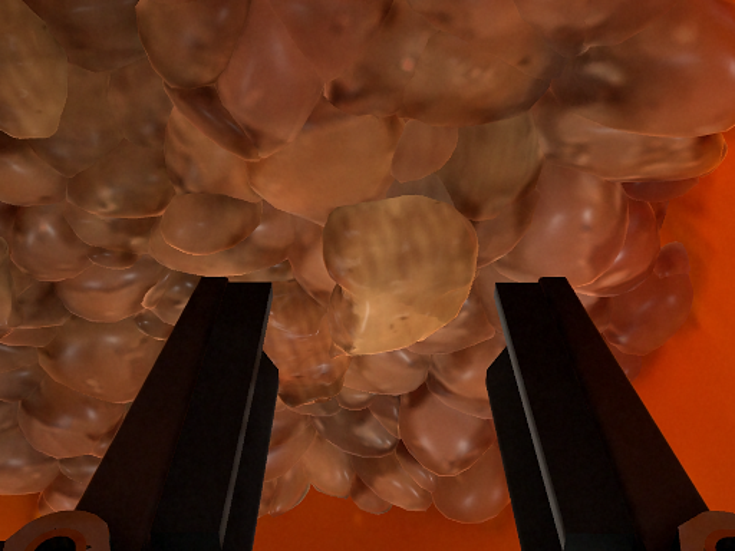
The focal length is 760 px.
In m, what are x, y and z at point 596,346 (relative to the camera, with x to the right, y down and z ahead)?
(0.033, 0.010, 0.111)

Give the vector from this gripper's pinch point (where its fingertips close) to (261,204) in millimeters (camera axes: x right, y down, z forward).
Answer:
(-27, -26, 39)

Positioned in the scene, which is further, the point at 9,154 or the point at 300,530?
the point at 300,530

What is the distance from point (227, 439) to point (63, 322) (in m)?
0.134

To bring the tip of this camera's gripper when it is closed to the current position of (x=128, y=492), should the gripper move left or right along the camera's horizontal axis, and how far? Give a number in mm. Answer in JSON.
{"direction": "left", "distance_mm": 30}

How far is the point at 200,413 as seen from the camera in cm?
10.0

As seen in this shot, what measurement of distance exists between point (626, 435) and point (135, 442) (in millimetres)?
61

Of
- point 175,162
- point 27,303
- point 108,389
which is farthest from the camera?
point 108,389

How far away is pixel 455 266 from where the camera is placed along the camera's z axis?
13.6cm

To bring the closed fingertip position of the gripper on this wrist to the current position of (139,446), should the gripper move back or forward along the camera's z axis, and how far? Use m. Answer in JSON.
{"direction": "back", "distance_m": 0.042}

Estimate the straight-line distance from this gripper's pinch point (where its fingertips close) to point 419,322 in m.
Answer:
0.012

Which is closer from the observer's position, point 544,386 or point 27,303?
point 544,386

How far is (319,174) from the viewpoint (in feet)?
0.460

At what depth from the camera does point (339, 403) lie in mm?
244

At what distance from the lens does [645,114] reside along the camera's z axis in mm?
127

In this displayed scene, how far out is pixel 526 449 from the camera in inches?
4.52

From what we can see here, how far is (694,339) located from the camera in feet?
0.612

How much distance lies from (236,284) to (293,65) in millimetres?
37

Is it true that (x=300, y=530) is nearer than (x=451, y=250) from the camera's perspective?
No

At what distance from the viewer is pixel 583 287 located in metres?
0.174

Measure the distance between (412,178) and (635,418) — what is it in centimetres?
5.9

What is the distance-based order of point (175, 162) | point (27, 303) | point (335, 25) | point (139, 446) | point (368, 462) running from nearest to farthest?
point (139, 446)
point (335, 25)
point (175, 162)
point (27, 303)
point (368, 462)

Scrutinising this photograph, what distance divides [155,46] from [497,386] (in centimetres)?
8.0

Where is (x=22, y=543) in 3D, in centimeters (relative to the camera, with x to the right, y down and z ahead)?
(-3.4, 2.6, 7.5)

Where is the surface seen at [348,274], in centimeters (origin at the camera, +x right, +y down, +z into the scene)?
(-0.4, 0.0, 13.8)

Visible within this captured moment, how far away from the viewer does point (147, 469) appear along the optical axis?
9.0cm

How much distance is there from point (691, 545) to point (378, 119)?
0.083 m
